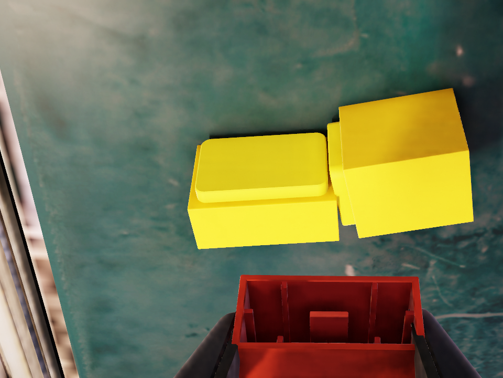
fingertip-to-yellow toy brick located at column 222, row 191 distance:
10.3 cm.
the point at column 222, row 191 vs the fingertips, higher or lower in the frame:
Higher.
